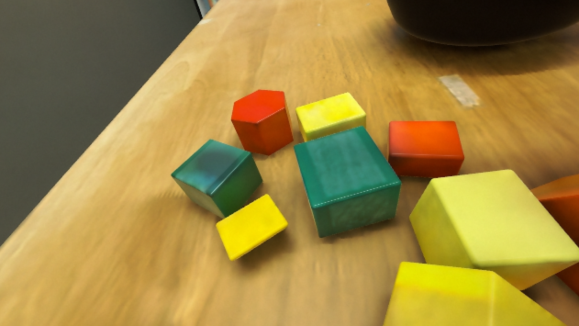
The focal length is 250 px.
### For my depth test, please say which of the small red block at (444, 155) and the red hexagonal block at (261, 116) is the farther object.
The red hexagonal block.

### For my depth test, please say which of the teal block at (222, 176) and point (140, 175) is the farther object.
Point (140, 175).

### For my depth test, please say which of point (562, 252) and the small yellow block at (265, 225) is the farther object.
The small yellow block at (265, 225).

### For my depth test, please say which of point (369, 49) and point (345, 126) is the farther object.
Point (369, 49).

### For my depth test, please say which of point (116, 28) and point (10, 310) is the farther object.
Point (116, 28).

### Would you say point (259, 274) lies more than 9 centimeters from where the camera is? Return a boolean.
True

